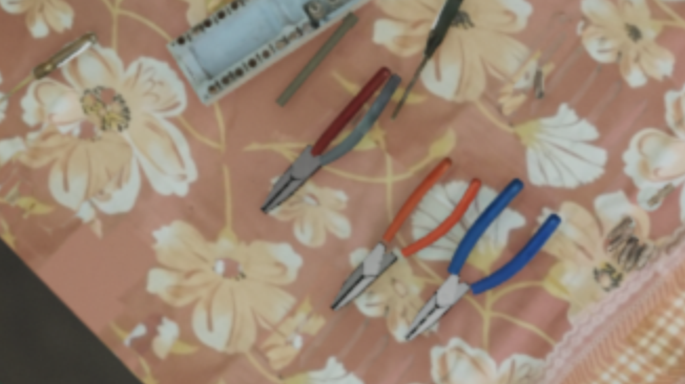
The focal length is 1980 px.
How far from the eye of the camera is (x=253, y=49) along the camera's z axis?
163.6cm

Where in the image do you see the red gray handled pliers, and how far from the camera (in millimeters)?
(280, 189), 1630 millimeters

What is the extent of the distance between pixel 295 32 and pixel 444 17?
12.3 cm

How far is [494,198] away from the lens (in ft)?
5.288

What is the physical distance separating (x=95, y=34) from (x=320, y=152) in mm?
216

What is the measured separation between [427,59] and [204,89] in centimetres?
18.5

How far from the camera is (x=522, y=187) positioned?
160.8cm

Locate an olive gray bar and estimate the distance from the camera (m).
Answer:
(322,53), 1.635 m

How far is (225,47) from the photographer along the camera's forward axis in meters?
1.644

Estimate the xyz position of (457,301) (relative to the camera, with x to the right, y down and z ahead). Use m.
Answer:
(0.092, 0.088, 1.606)

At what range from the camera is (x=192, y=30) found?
1631 mm

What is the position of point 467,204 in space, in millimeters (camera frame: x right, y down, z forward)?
(101, 10, 1612)

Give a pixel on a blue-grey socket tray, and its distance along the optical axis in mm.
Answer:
(223, 57), 1643 mm

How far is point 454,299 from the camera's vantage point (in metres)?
1.606

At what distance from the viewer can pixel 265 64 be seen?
163.3 cm

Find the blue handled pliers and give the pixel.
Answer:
[417,328]

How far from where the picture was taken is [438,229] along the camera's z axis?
5.290 feet

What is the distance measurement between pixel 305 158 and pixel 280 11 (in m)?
0.124
